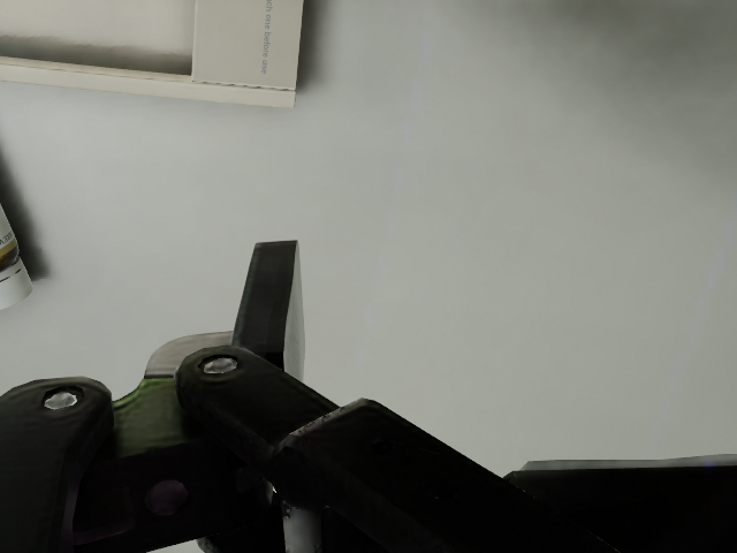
Operator: How much distance separates the camera from the spot at (506, 212) (mm)?
Robot: 379 mm
Operator: Let me know the depth of the spot at (339, 383). [mm]
Robot: 401 mm
Operator: What's the spatial distance between the spot at (145, 53) and the spot at (569, 369) (mm)?
Robot: 218 mm
Operator: I'm trying to figure out if the spot at (145, 53) or the spot at (569, 369) is closer to the camera. Which?
Robot: the spot at (145, 53)
